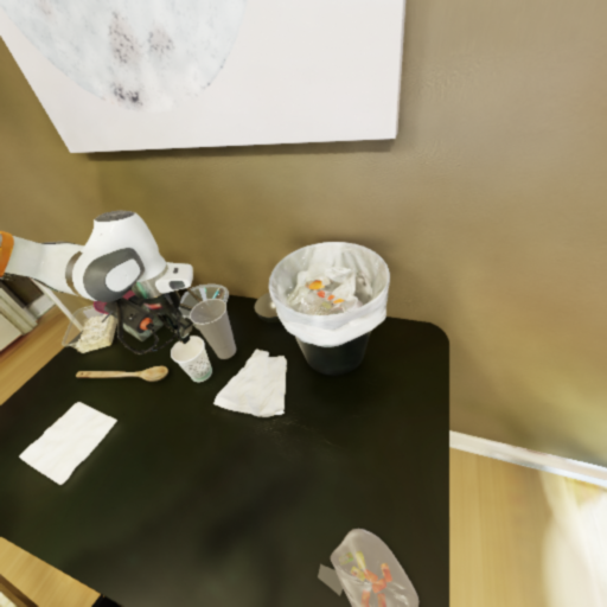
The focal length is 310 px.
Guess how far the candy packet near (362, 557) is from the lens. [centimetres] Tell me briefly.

Its depth is about 53.5 centimetres.

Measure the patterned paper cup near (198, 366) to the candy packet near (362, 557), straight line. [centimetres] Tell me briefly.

About 55.1 centimetres apart.

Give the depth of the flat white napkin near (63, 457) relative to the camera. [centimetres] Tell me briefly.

Approximately 76.0 centimetres.

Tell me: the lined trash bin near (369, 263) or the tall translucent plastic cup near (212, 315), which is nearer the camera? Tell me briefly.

That would be the lined trash bin.

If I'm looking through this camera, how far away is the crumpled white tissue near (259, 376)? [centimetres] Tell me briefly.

85.7 centimetres, roughly.

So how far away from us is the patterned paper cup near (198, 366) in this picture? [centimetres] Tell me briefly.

Looks like 83.0 centimetres.

